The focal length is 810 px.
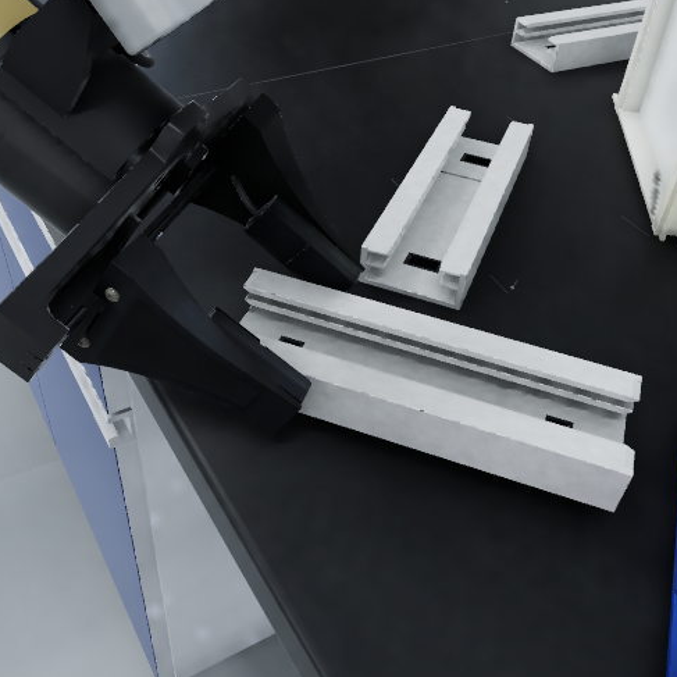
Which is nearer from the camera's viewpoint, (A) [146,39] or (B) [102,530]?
(A) [146,39]

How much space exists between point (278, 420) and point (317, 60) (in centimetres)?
34.6

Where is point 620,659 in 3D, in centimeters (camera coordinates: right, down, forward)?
(8.4, 9.6, 24.3)

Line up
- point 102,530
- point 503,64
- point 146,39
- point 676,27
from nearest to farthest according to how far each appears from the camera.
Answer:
point 146,39, point 676,27, point 503,64, point 102,530

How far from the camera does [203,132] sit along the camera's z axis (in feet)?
0.901

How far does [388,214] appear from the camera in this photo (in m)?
0.374

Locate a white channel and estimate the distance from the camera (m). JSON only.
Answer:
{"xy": [509, 382], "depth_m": 0.307}

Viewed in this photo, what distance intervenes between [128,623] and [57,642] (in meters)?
0.087

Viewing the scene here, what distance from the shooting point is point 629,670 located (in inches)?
9.46

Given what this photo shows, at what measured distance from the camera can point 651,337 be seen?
35.3cm

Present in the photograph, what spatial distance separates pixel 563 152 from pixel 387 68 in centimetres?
14.0

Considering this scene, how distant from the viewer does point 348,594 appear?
0.828 ft

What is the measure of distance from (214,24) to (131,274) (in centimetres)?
40.1

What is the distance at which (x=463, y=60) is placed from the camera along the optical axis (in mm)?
557

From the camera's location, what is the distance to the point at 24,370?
0.228 metres

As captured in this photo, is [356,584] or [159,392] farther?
[159,392]

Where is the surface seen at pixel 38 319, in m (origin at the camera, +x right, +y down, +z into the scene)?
(-0.083, -0.005, 0.220)

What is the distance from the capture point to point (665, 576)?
26.5 centimetres
